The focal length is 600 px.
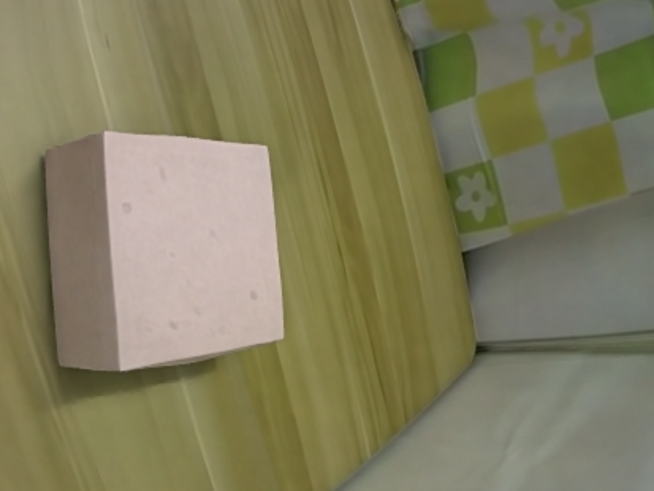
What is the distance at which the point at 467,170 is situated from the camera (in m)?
0.663

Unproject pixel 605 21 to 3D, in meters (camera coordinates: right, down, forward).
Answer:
(0.286, -0.215, 0.529)

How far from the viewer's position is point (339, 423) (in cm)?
50.2

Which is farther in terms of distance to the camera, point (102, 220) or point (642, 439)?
point (642, 439)

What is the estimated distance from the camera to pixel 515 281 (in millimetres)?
665

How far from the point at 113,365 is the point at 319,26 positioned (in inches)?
14.86

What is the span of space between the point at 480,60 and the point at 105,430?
1.719ft

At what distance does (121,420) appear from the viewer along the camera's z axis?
1.123 feet

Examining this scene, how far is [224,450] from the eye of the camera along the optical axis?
0.403 m

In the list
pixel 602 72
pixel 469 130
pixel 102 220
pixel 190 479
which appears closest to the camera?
pixel 102 220

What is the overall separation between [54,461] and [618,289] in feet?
1.813

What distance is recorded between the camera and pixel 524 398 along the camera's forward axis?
22.68 inches

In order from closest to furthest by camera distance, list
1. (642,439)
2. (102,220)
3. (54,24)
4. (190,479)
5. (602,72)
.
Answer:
(102,220) < (54,24) < (190,479) < (642,439) < (602,72)

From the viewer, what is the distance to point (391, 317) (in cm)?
57.3

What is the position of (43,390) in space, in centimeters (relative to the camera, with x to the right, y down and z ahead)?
(-15.7, 8.5, 30.5)

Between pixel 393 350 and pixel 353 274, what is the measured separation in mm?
94

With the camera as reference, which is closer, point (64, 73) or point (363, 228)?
point (64, 73)

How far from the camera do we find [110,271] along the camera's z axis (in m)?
0.277

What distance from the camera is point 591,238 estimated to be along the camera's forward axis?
1.948 feet

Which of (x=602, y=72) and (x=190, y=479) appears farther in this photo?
(x=602, y=72)

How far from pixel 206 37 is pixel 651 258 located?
479mm

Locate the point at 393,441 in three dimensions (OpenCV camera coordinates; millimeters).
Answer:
(68, 188, 559)

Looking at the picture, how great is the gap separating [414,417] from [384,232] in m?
0.192
